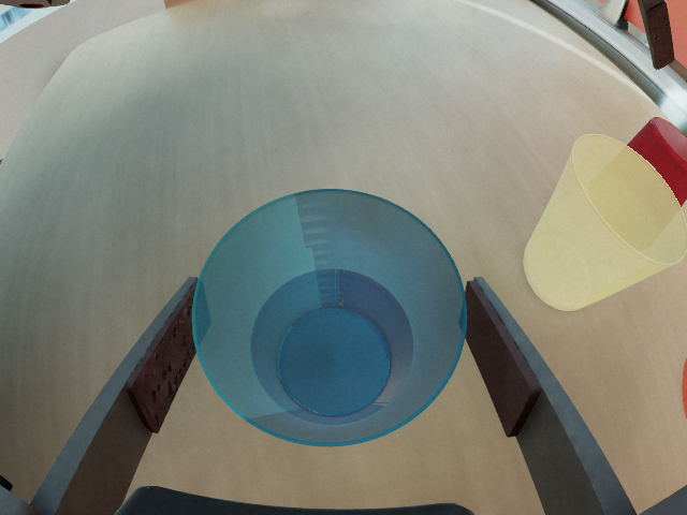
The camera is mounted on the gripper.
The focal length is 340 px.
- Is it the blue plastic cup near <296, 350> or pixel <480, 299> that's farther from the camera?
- The blue plastic cup near <296, 350>
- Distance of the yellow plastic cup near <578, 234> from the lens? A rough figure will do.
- 12 centimeters
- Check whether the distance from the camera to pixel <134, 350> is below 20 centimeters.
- Yes
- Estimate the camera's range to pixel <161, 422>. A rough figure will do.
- 8 centimeters
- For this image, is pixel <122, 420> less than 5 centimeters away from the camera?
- No
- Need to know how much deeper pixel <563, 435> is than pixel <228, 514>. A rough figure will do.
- 4 centimeters
